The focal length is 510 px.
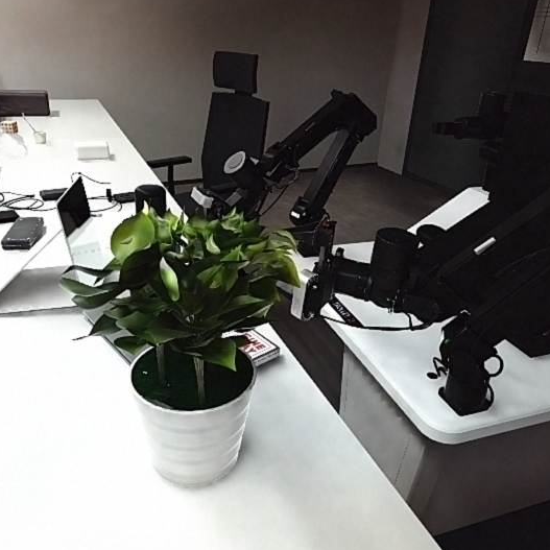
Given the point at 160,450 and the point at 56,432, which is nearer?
the point at 160,450

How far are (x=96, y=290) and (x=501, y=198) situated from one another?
114.3 centimetres

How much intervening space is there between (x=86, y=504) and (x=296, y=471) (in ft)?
0.868

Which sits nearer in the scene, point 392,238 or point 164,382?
point 164,382

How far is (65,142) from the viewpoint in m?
2.351

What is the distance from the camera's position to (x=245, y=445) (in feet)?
2.321

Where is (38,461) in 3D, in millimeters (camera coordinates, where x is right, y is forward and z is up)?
(-310, 657, -244)

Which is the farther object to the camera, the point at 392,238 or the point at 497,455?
the point at 497,455

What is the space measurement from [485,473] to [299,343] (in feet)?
3.707

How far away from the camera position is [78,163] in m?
2.024

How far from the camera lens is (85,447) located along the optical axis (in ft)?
2.247

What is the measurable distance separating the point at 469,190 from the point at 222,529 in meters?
1.184

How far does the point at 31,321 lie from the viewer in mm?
955

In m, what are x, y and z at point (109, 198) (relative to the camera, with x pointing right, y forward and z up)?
(-0.528, 1.597, 0.242)

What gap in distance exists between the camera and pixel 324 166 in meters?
1.242

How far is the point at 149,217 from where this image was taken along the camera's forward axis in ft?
1.854

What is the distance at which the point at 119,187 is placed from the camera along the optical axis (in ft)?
5.776

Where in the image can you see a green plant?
(192, 378)

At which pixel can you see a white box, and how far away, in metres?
[95, 153], 2.071 metres
